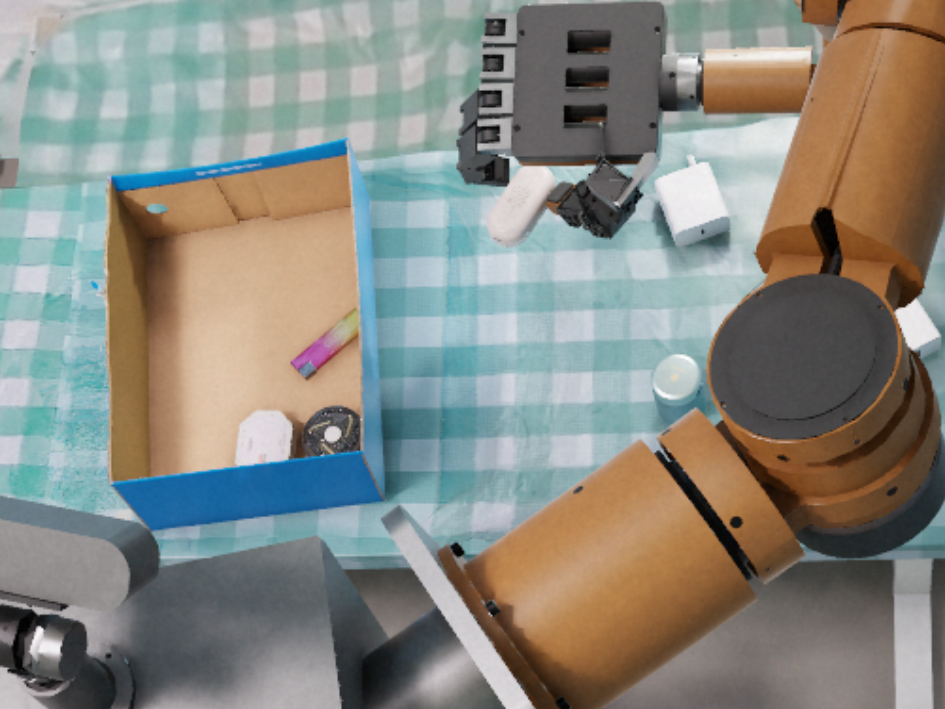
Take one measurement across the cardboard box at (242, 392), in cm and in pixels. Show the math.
Real size ≈ 33.4 cm
Edges: (228, 162), (250, 518)
Apparent size = sqrt((250 - 228)^2 + (518 - 162)^2) = 357 px
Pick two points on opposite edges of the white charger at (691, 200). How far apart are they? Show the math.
Real size ≈ 6.6 cm
Edges: (680, 169), (705, 238)
Apparent size = sqrt((705 - 680)^2 + (238 - 169)^2) = 73 px
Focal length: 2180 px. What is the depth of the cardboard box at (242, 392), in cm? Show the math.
Distance from the camera = focal length * real size / apparent size = 2180 * 33.4 / 357 = 204.0 cm
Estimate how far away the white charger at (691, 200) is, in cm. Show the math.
Distance from the camera = focal length * real size / apparent size = 2180 * 6.6 / 73 = 197.1 cm
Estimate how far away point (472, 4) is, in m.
2.496
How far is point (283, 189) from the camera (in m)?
2.049
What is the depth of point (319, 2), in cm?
255.0
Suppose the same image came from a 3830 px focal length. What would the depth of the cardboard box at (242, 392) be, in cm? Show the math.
Distance from the camera = focal length * real size / apparent size = 3830 * 33.4 / 357 = 358.3 cm
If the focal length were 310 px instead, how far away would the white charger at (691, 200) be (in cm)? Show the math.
Distance from the camera = focal length * real size / apparent size = 310 * 6.6 / 73 = 28.0 cm
